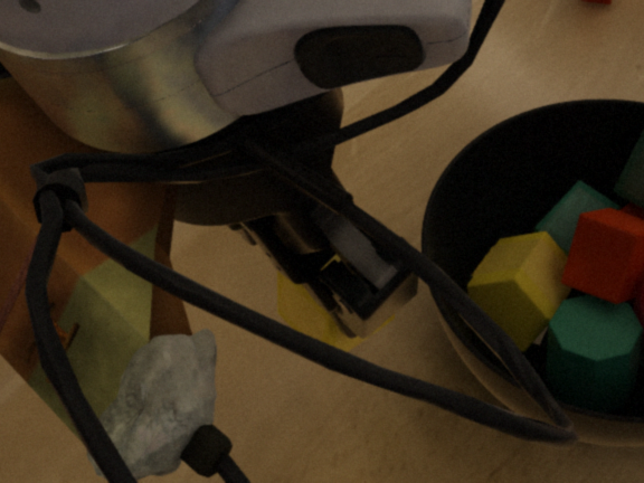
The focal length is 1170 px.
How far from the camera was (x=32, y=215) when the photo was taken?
315 mm

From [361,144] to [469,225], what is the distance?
9.9cm

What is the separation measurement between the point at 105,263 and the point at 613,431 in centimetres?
23.8

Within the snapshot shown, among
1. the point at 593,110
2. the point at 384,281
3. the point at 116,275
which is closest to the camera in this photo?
the point at 116,275

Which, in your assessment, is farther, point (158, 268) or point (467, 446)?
point (467, 446)

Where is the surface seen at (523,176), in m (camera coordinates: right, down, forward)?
(0.097, -0.032, 0.561)

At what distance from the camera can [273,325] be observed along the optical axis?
0.202 m

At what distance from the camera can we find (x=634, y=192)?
1.740ft

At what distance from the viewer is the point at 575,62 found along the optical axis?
65.3 centimetres

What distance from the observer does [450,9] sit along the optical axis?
28.3 centimetres

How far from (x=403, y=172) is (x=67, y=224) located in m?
0.371

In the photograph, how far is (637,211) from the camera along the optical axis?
1.753 feet

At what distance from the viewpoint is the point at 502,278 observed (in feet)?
1.660

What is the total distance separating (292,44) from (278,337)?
0.106 m

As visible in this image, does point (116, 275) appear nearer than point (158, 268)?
No

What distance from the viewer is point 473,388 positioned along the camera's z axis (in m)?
0.531

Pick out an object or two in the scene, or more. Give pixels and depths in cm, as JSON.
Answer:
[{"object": "orange block", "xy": [602, 237], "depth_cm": 49.7}]

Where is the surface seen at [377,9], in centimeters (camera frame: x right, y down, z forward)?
(1.3, -5.6, 28.1)
